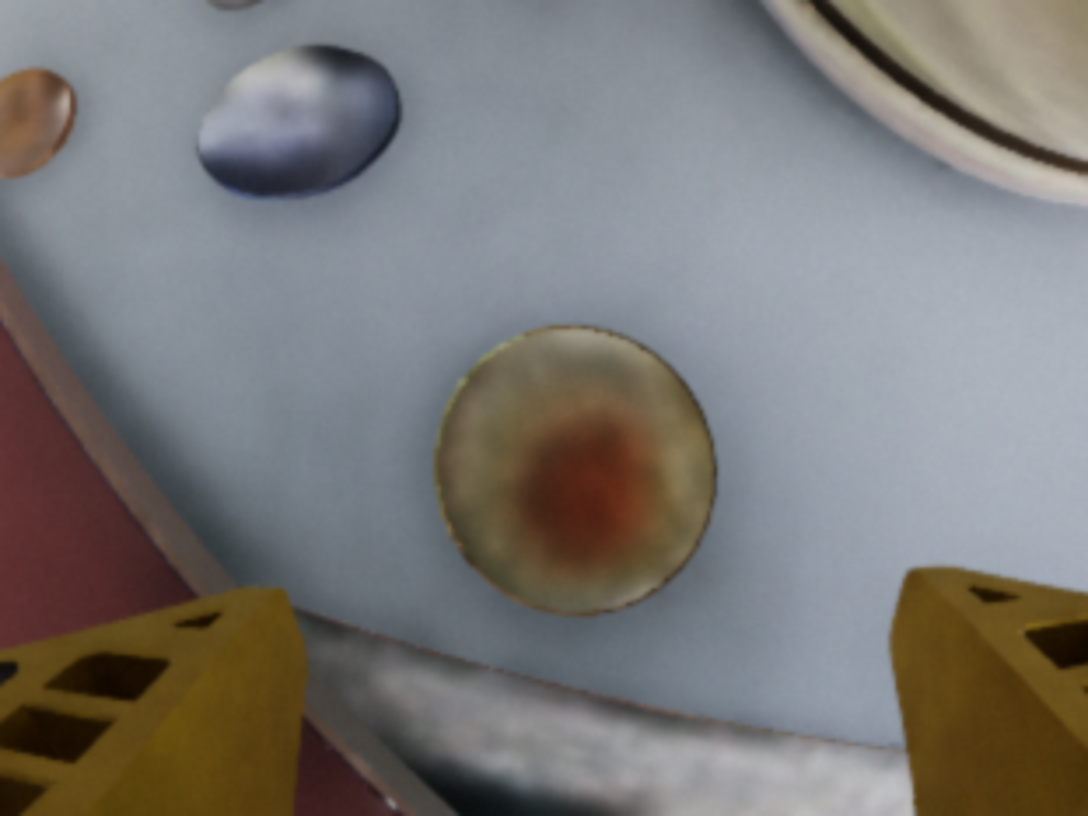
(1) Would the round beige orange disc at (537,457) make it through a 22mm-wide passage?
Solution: No.
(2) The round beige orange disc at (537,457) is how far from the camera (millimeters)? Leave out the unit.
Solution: 131
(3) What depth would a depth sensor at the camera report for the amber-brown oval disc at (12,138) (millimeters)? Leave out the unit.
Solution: 139
